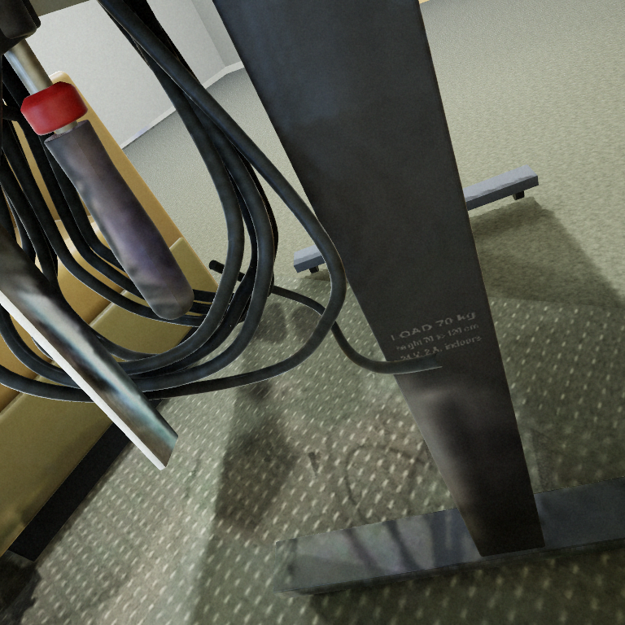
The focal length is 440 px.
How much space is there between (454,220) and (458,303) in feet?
0.194

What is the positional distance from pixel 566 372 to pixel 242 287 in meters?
0.706

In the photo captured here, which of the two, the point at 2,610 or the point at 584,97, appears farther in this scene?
the point at 584,97

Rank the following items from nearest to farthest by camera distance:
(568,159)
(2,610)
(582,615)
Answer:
(582,615), (2,610), (568,159)

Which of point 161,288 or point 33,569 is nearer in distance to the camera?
point 161,288

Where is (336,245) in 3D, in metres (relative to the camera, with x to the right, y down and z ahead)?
(0.013, -0.037, 0.243)

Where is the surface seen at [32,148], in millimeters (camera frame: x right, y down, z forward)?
(-134, -78, 209)

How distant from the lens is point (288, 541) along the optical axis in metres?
0.643

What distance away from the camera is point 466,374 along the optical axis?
31.3cm

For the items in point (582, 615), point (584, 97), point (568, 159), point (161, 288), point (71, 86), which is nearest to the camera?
point (71, 86)

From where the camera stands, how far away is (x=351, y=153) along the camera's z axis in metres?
0.210

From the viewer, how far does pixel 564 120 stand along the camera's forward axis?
1.328 metres

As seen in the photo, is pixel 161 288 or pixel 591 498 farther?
pixel 591 498

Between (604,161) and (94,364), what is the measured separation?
51.52 inches

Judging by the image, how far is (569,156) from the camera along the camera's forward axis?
118.4 centimetres

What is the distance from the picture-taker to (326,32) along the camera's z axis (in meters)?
0.178

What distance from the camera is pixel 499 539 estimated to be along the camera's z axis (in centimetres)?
49.4

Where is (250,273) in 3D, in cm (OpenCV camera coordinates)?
(-2.8, -1.8, 19.7)

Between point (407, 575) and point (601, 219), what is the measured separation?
0.854 metres

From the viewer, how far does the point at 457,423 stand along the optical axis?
35.1 centimetres

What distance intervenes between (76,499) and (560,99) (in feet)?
5.866

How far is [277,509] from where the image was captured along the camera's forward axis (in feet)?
2.556

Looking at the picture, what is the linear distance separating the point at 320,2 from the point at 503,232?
3.331ft
